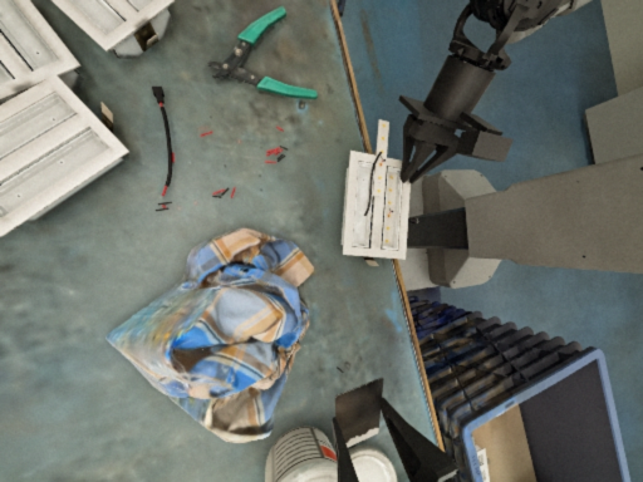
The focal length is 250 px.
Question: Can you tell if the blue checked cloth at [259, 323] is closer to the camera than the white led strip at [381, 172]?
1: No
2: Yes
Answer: 2

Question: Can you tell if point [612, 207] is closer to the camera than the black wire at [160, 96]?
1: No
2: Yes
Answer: 1

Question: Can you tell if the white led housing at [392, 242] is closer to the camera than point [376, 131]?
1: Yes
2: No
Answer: 1

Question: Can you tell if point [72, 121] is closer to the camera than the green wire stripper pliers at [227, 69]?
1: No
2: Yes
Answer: 2

